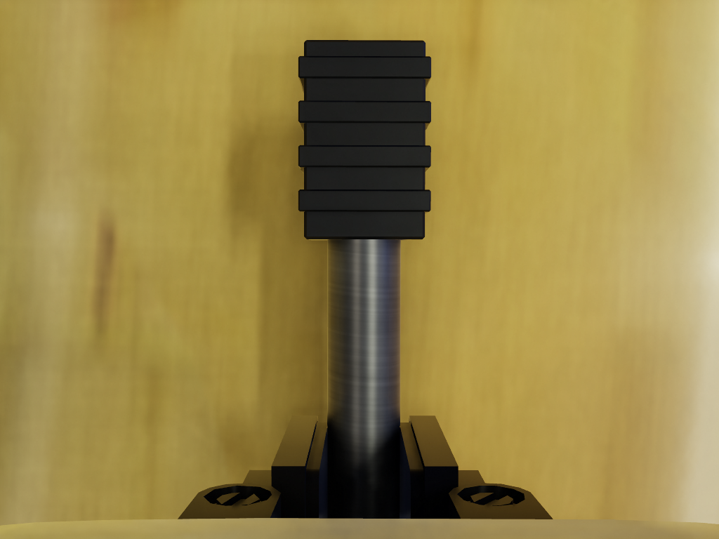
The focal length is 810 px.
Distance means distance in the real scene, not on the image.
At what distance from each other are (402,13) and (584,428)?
10.6 centimetres

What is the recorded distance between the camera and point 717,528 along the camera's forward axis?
81mm

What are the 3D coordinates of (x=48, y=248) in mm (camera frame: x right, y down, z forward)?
(-73, -5, 189)

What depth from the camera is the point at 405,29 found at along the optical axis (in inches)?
7.36

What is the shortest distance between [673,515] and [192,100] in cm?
14.8

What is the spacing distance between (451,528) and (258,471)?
0.07 meters

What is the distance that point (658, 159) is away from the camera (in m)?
0.19

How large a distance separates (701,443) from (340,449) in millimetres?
93

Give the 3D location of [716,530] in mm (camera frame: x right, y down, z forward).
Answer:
(35, 26, 80)

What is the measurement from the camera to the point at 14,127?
0.19 m

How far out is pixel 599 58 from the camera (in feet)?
0.61

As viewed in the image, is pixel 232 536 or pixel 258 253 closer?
pixel 232 536

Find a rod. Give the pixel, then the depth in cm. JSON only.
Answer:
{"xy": [369, 145], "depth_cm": 14.6}

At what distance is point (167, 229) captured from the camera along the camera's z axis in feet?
0.62

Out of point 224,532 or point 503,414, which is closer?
point 224,532

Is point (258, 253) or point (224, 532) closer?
point (224, 532)

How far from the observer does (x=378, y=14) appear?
18.7cm

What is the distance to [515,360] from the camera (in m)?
0.19
